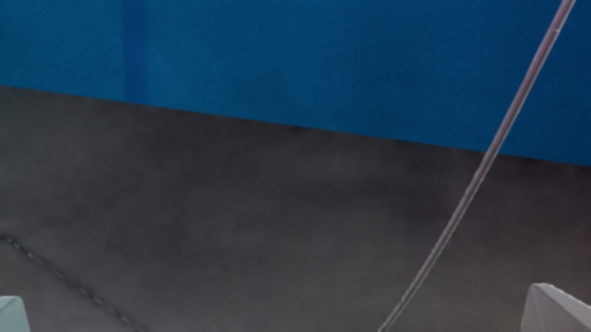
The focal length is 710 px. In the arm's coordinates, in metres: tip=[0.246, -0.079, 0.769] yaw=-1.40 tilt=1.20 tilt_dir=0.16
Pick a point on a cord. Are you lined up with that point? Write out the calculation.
Cord: at (551, 36)
Going straight down, the gripper lands: below the picture
Offset right in the picture ≈ 0.127 m
Offset up in the picture ≈ 0.191 m
Picture right, in the arm's axes = (cos(yaw), sin(yaw)) = (cos(-1.40), sin(-1.40)) = (0.170, -0.985)
Picture up, in the arm's axes = (-sin(yaw), cos(yaw)) = (0.985, 0.170)
Move = offset right × picture right + offset up × picture up = 0.127 × (0.170, -0.985) + 0.191 × (0.985, 0.170) = (0.210, -0.093) m
New position = tip + move = (0.246, -0.079) + (0.210, -0.093) = (0.456, -0.172) m
Length of the move = √(0.210² + (-0.093)²) = 0.230 m
Lined up (within 0.02 m)? 0.230 ≥ 0.02, so no
